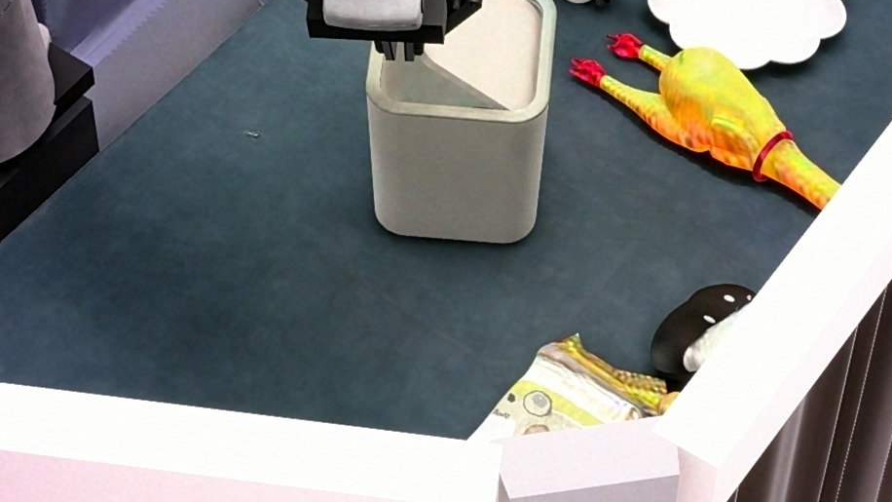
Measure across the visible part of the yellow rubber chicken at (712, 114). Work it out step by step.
Real size: about 7.5 cm
Edge pixels: (688, 149), (742, 72)
Size in the image = sqrt((742 - 688)^2 + (149 - 72)^2) = 94 px
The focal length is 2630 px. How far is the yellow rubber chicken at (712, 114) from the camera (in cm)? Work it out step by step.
Distance from the camera = focal length * real size / size in the image = 2630 * 7.5 / 94 = 209.8 cm
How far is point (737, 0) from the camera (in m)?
2.242
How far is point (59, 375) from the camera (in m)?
1.990
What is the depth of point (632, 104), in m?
2.147
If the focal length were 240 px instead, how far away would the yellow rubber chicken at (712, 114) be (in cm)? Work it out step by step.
Distance from the camera = focal length * real size / size in the image = 240 * 7.5 / 94 = 19.1 cm
